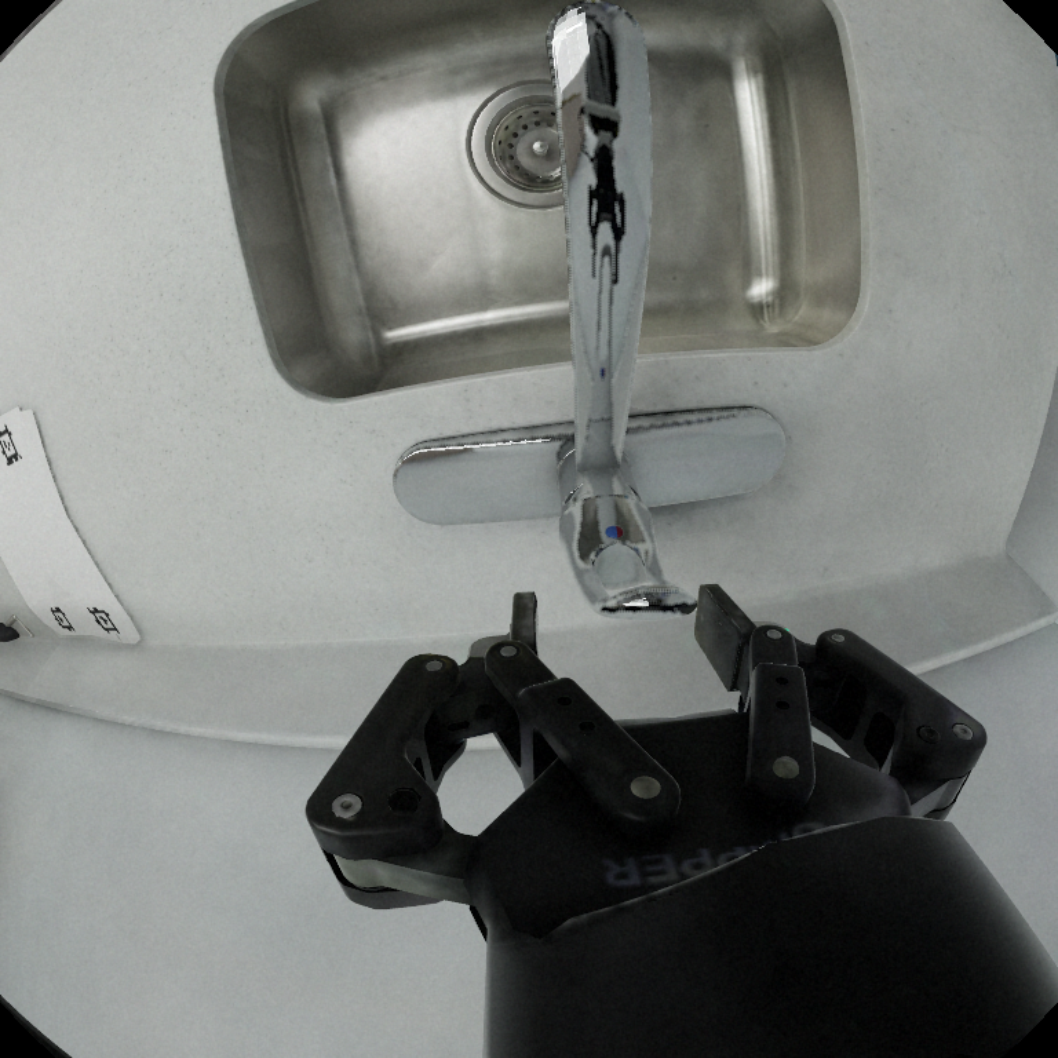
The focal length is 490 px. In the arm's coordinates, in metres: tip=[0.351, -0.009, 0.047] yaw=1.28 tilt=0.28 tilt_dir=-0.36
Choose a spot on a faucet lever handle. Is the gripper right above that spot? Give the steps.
Faucet lever handle: at (620, 531)
Going straight down, the gripper lands at: (603, 542)
Error right in the picture ≈ 0.008 m
Error up in the picture ≈ 0.002 m
Picture right, in the arm's axes = (cos(yaw), sin(yaw)) = (cos(1.28), sin(1.28)) = (0.287, 0.958)
Picture up, in the arm's axes = (-sin(yaw), cos(yaw)) = (-0.958, 0.287)
Move = error right · picture right + error up · picture up = 0.008 · (0.287, 0.958) + 0.002 · (-0.958, 0.287) = (0.000, 0.008) m
Goal = tip + move = (0.351, -0.009) + (0.000, 0.008) = (0.351, -0.001) m
Length of the move = √(0.000² + 0.008²) = 0.008 m
Lined up (within 0.02 m)? 0.008 < 0.02, so yes
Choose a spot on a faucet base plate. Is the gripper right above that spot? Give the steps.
Faucet base plate: at (511, 467)
Going straight down, the gripper lands at: (603, 542)
Error right in the picture ≈ -0.042 m
Error up in the picture ≈ -0.010 m (as if seen from straight overhead; perspective puts the point's pixel above the landing spot)
Picture right, in the arm's axes = (cos(yaw), sin(yaw)) = (cos(1.28), sin(1.28)) = (0.287, 0.958)
Picture up, in the arm's axes = (-sin(yaw), cos(yaw)) = (-0.958, 0.287)
Move = error right · picture right + error up · picture up = -0.042 · (0.287, 0.958) + (-0.010) · (-0.958, 0.287) = (-0.002, -0.043) m
Goal = tip + move = (0.351, -0.009) + (-0.002, -0.043) = (0.349, -0.052) m
Length of the move = √((-0.002)² + (-0.043)²) = 0.043 m
Lined up (within 0.02 m)? 0.043 ≥ 0.02, so no
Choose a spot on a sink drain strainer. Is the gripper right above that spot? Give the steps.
Sink drain strainer: at (528, 146)
Going straight down, the gripper lands at: (603, 542)
Error right in the picture ≈ -0.029 m
Error up in the picture ≈ 0.209 m
Picture right, in the arm's axes = (cos(yaw), sin(yaw)) = (cos(1.28), sin(1.28)) = (0.287, 0.958)
Picture up, in the arm's axes = (-sin(yaw), cos(yaw)) = (-0.958, 0.287)
Move = error right · picture right + error up · picture up = -0.029 · (0.287, 0.958) + 0.209 · (-0.958, 0.287) = (-0.209, 0.032) m
Goal = tip + move = (0.351, -0.009) + (-0.209, 0.032) = (0.142, 0.023) m
Length of the move = √((-0.209)² + 0.032²) = 0.211 m
Lined up (within 0.02 m)? 0.211 ≥ 0.02, so no
